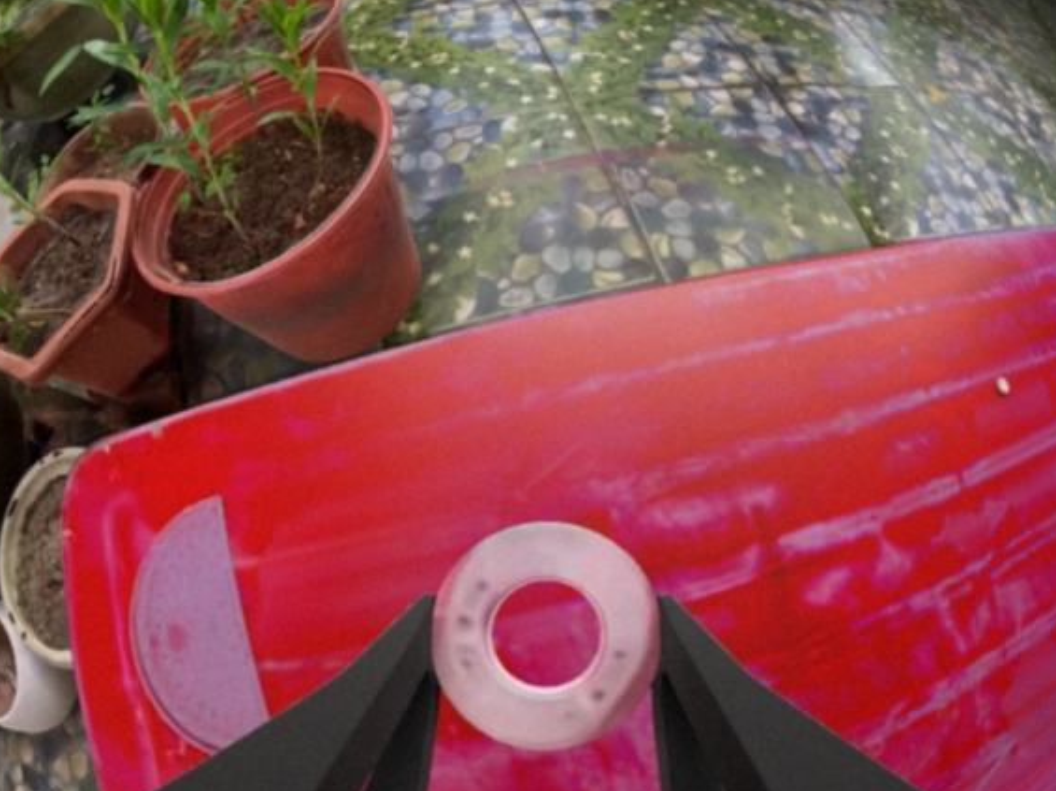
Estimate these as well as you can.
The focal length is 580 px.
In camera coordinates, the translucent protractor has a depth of 19.9cm.
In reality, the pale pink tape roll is 4.1cm wide.
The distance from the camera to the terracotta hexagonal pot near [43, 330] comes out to 51.5cm.
